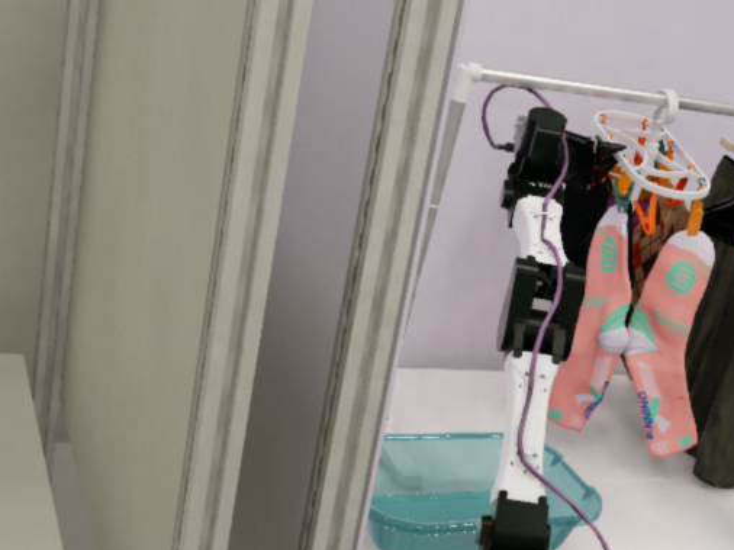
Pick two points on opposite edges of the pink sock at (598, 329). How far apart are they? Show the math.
True span ≈ 34.1 cm
Endpoints: (571, 429), (626, 230)
Span in pixels = √((626 - 571)² + (429 - 230)²) = 206 px
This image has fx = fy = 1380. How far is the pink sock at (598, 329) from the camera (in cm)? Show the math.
Depth = focal length · true span / span in pixels = 1380 · 34.1 / 206 = 228.4 cm
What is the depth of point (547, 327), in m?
1.782
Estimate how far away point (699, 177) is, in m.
2.101
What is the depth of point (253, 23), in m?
1.031
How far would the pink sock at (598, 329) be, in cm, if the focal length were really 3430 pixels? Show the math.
Depth = focal length · true span / span in pixels = 3430 · 34.1 / 206 = 567.8 cm
